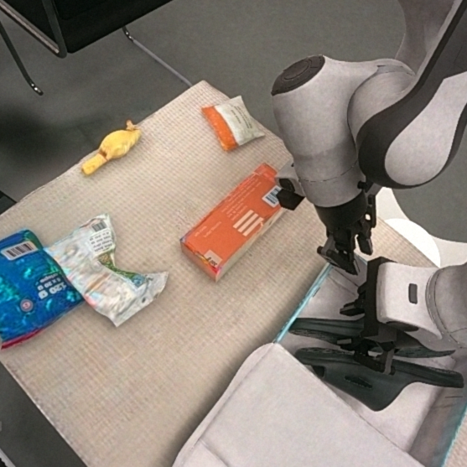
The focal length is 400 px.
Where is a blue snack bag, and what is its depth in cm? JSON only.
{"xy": [22, 283], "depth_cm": 60.1}
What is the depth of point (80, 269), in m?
0.599
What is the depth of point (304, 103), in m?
0.437
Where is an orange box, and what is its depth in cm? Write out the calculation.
Location: (230, 223)
Edge pixels: (220, 202), (257, 239)
Span in the image = sqrt((257 - 220)**2 + (239 - 202)**2) = 52 px
Actual span ~ 9.4 cm
Distance from the camera = focal length * actual span / span in the image = 400 * 9.4 / 52 = 72.3 cm
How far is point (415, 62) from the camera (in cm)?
73.2
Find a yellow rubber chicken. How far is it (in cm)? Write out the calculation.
Location: (121, 142)
Edge pixels: (81, 170), (138, 128)
Span in the image = sqrt((138 - 81)**2 + (170 - 128)**2) = 71 px
Actual span ~ 13.0 cm
Distance from the camera = focal length * actual span / span in the image = 400 * 13.0 / 71 = 73.2 cm
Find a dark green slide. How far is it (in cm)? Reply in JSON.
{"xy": [381, 386], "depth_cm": 56.2}
